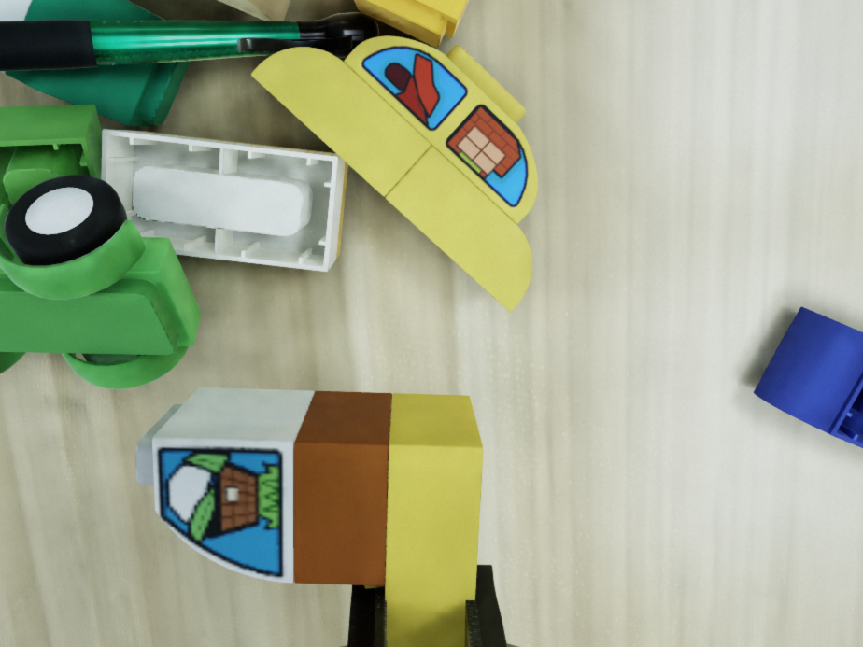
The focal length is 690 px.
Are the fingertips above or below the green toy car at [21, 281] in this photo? below
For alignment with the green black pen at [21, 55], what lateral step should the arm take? 100 millimeters to the left
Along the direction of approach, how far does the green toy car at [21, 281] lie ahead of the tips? 19 millimeters
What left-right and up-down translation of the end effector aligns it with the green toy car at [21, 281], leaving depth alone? 98 millimeters to the left, 73 millimeters up
